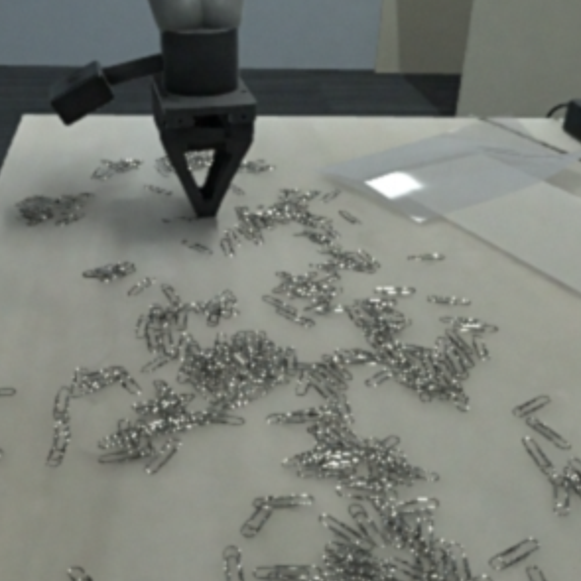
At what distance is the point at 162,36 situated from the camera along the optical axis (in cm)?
61.3

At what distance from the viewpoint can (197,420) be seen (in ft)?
1.487

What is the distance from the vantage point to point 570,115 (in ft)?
3.022

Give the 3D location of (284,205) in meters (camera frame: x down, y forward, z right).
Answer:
(-0.069, 0.711, -0.006)

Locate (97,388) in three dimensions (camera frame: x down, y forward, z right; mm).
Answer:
(53, 470, -104)

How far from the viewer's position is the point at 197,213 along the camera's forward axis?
0.677 m

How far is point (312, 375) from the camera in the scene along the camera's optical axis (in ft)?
1.627

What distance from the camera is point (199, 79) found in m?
0.613

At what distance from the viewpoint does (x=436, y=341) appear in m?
0.539

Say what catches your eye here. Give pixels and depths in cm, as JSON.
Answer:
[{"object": "flat rectangular sheet", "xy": [576, 247], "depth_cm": 66.5}, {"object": "translucent plastic sleeve", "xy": [507, 146], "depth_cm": 82.7}]

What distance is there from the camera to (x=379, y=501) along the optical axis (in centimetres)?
41.0
